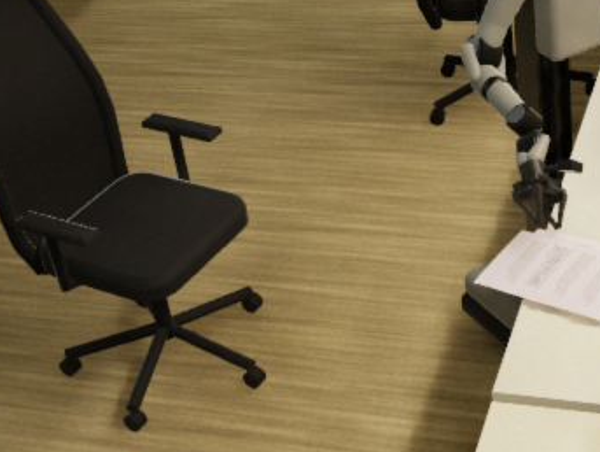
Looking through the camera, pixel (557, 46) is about 3.41 m away.
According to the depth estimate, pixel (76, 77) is 4.05 m from the camera.
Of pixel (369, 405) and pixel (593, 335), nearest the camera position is pixel (593, 335).
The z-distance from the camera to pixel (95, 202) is 4.06 m.
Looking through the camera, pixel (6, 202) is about 3.82 m away.
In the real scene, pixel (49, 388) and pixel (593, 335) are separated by 2.01 m, point to point.
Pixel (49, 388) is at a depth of 4.19 m.
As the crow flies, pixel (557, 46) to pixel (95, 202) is 1.44 m.
